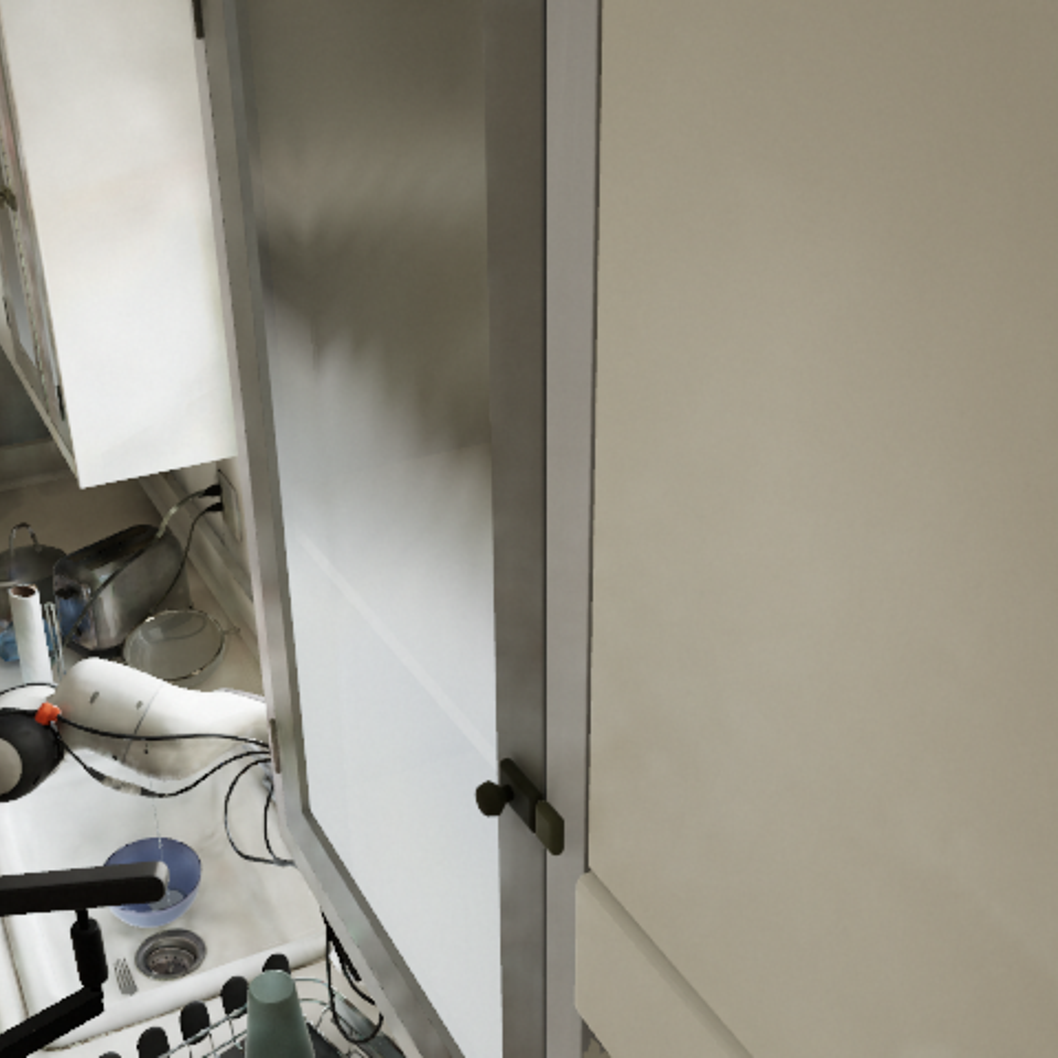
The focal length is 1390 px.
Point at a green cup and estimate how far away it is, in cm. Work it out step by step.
Pixel: (276, 1034)
Endpoints: (247, 1013), (304, 1013)
Apparent span = 304 - 247 = 57 px
Real span ≈ 6.8 cm
Depth = focal length · real span / apparent span = 1390 · 6.8 / 57 = 165.8 cm
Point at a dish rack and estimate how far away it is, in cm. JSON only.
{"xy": [157, 1048], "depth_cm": 167.3}
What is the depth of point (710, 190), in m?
0.516
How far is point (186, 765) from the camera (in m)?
1.602
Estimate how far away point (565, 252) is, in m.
0.624
